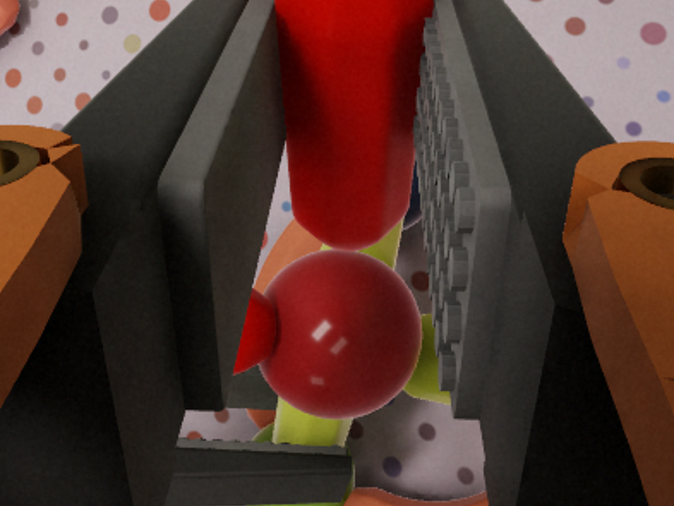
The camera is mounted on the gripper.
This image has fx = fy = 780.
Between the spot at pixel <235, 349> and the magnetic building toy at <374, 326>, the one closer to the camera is the spot at pixel <235, 349>.
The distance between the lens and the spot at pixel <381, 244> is 18.3 cm.
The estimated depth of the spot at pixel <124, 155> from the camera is 5.1 cm.
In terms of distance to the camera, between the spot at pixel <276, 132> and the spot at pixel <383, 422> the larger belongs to the spot at pixel <383, 422>.
